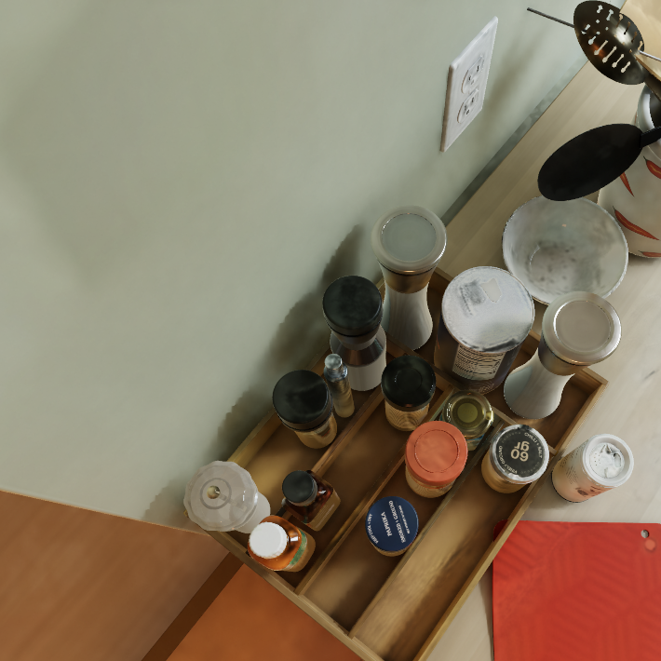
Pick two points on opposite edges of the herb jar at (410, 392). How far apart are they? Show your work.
Actual size ≈ 4.7 cm
Opposite edges: (382, 392), (434, 392)
Size in the image = 434 - 382 = 52 px
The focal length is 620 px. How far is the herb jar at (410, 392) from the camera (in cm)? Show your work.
Distance from the camera = focal length · actual size / size in the image = 620 · 4.7 / 52 = 56.0 cm
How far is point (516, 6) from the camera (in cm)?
56.1
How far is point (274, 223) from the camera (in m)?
0.434
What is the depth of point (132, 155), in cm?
28.7
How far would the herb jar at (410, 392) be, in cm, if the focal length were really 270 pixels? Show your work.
Distance from the camera = focal length · actual size / size in the image = 270 · 4.7 / 52 = 24.4 cm
